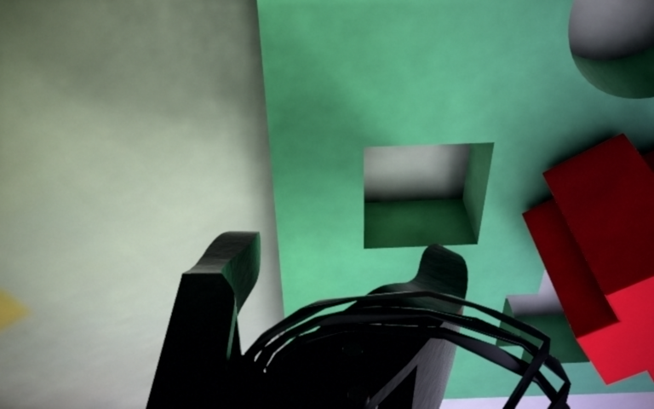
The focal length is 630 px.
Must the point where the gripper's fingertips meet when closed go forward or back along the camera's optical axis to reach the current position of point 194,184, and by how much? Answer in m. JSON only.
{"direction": "forward", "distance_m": 0.033}

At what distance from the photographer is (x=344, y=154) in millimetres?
155

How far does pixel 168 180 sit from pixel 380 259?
0.07m

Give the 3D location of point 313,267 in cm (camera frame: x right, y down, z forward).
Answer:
(-0.4, 1.7, 17.7)

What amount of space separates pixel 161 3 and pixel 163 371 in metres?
0.09

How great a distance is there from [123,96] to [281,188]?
50mm

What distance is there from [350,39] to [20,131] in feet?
0.32

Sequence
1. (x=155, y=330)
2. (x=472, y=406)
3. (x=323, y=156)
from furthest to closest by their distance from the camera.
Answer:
(x=472, y=406)
(x=155, y=330)
(x=323, y=156)

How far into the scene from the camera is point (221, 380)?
0.10 meters

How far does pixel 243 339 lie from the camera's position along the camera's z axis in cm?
22.8

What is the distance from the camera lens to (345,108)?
0.15 m

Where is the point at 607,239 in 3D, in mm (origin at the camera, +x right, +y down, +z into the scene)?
(59, 7, 133)

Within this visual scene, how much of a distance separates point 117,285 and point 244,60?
0.09m

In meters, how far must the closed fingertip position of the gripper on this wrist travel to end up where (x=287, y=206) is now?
0.02

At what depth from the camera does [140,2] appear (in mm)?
153

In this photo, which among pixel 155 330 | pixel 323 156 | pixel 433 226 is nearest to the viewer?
pixel 323 156

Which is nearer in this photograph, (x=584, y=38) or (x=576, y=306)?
(x=576, y=306)

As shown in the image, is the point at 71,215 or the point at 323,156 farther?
the point at 71,215

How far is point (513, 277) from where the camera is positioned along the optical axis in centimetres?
18.2

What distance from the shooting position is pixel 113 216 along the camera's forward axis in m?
0.19

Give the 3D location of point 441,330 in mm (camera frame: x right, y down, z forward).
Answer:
(15, 17, 84)

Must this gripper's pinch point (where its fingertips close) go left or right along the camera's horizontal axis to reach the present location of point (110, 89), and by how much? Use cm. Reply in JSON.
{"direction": "left", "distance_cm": 5.6}

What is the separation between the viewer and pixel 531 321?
0.22 metres

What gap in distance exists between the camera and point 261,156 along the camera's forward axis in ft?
0.59

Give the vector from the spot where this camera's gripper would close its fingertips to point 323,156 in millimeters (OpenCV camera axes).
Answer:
(1, -20, 2)

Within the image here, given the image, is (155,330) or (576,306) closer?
(576,306)

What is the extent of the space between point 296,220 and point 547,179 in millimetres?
64
